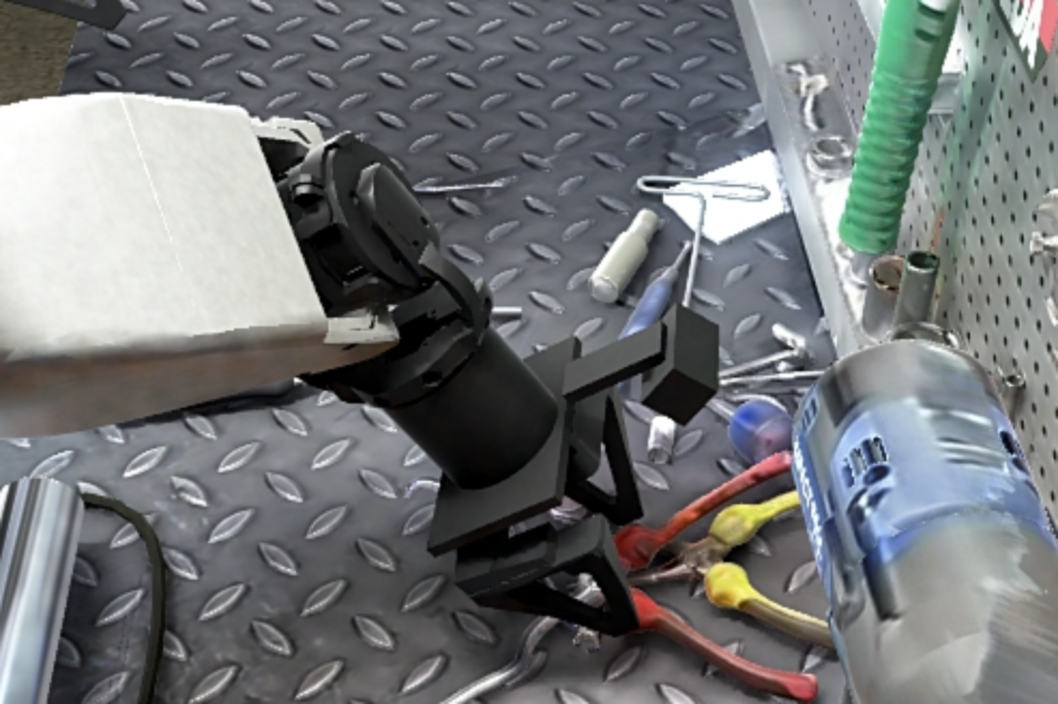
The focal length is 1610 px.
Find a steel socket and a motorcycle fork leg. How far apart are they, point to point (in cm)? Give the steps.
Steel socket: pixel (913, 305), depth ≈ 82.6 cm
Motorcycle fork leg: pixel (16, 683), depth ≈ 65.4 cm
Gap in the image plane ≈ 41.9 cm
Depth gap = 82.6 - 65.4 = 17.2 cm
Distance = √(gap in the image plane² + depth gap²) = √(41.9² + 17.2²) = 45.3 cm
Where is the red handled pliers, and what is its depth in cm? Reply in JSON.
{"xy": [758, 675], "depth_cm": 73.1}
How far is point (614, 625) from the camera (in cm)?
72.5
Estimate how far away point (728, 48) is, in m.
1.155
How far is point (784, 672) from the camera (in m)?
0.733
